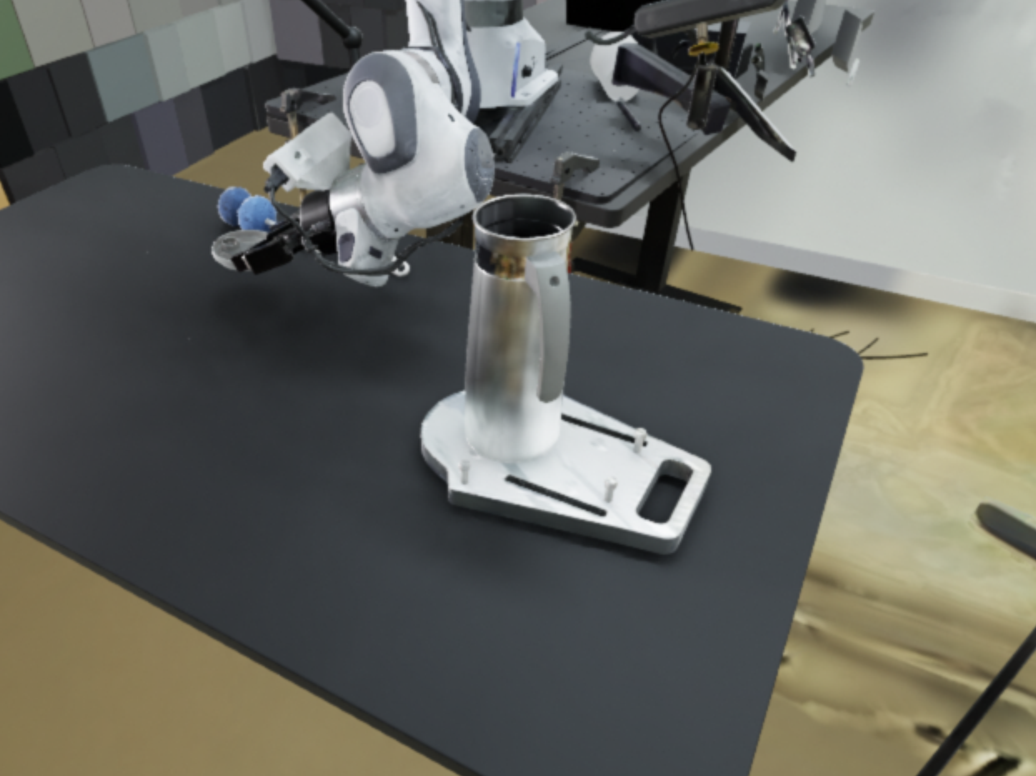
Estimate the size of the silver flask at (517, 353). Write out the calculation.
Actual span ≈ 24.2 cm
Edge pixels: (512, 462), (525, 194)
Span in pixels = √((525 - 512)² + (462 - 194)²) = 268 px
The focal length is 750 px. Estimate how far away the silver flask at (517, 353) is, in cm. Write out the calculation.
Distance = focal length × actual span / span in pixels = 750 × 24.2 / 268 = 67.7 cm
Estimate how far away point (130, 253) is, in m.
1.13
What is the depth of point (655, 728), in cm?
55.2
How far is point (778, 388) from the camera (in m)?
0.84
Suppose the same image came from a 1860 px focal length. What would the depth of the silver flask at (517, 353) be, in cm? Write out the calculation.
Distance = focal length × actual span / span in pixels = 1860 × 24.2 / 268 = 168.0 cm
